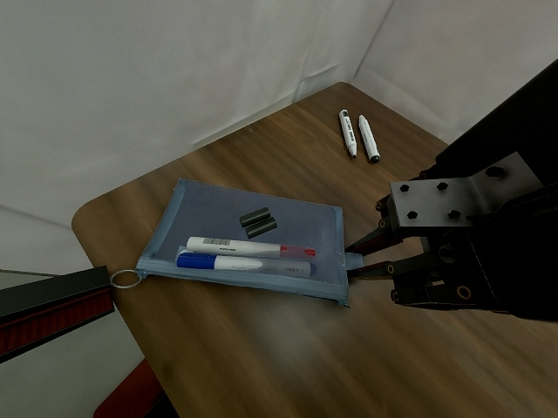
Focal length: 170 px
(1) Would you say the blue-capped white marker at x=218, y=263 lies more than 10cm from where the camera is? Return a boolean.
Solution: True
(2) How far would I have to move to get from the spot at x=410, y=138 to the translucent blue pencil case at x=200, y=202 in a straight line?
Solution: 44.0cm
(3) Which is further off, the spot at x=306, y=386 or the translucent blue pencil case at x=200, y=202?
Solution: The translucent blue pencil case at x=200, y=202
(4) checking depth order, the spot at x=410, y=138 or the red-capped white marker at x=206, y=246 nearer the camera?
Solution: The red-capped white marker at x=206, y=246
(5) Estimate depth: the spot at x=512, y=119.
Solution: 7.4cm
